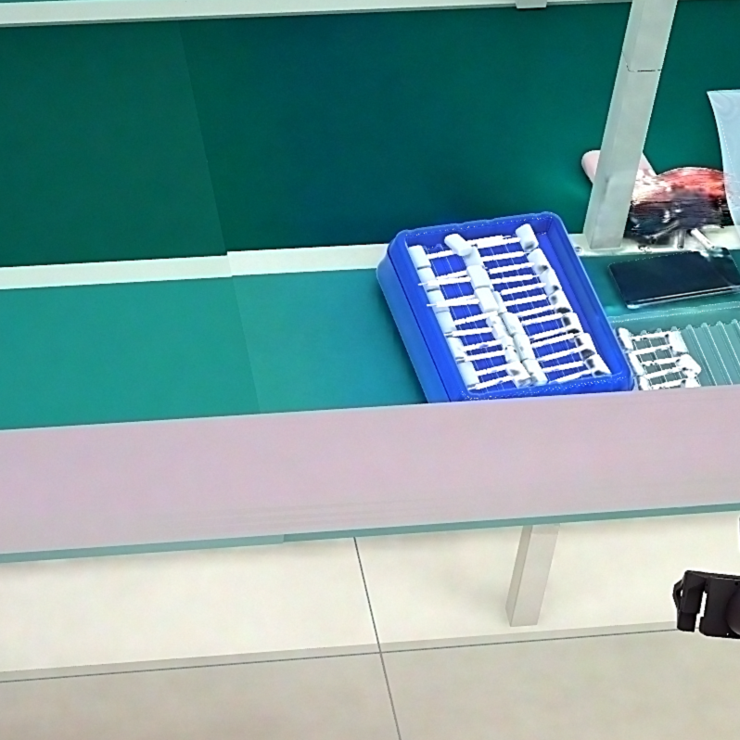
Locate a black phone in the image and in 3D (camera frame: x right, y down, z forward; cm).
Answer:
(698, 278), at (40.7, -11.3, 427.6)

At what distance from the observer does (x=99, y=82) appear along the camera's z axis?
4.42 meters

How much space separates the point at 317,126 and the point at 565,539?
0.85 meters

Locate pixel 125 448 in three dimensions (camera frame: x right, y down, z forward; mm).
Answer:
(-171, 55, 2409)

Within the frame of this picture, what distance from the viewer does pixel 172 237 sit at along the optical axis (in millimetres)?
4246

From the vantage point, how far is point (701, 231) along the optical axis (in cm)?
434.4

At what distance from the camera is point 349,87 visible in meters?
4.46

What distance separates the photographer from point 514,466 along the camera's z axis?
2.44 metres

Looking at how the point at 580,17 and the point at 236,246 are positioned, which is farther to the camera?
the point at 580,17

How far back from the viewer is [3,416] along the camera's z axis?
4011 mm

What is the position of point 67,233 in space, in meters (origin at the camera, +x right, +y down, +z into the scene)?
(-0.371, -0.168, 4.232)

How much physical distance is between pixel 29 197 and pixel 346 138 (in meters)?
0.42

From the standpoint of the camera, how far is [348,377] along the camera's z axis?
4.11 meters

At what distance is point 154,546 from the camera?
12.870 feet

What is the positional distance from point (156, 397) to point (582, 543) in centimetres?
108.0

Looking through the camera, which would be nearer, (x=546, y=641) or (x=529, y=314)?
(x=529, y=314)

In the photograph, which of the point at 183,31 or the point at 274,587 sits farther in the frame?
the point at 274,587

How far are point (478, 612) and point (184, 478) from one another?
8.152ft
